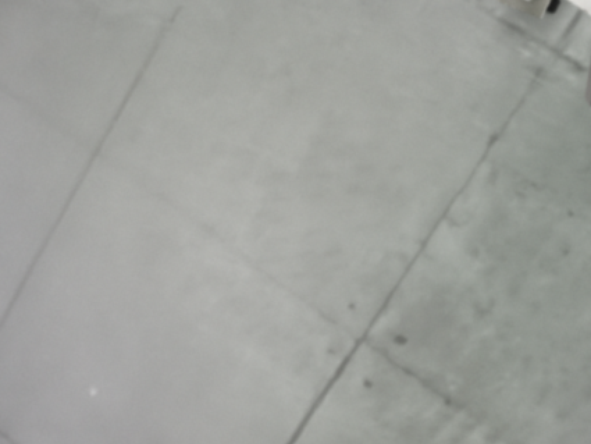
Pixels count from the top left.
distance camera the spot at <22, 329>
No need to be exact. Somewhere near 127cm.
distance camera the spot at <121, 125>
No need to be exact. Somewhere near 121cm.
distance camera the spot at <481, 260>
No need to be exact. Somewhere near 113cm.
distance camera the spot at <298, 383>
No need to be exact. Somewhere near 119cm.
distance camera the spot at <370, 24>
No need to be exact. Somewhere near 113cm.
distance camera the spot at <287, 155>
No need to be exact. Somewhere near 117cm.
